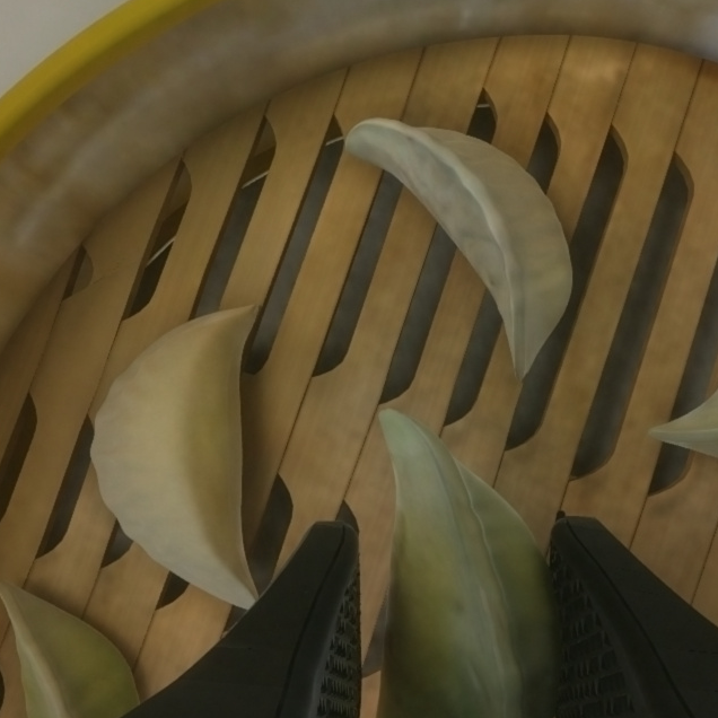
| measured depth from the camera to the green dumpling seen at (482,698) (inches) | 3.8 |
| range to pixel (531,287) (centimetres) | 15.8 |
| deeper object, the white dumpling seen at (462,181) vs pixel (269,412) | pixel (269,412) |
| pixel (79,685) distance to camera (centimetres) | 15.7 |
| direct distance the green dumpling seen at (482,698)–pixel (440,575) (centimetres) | 1.4 |
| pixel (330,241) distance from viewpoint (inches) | 7.0 |
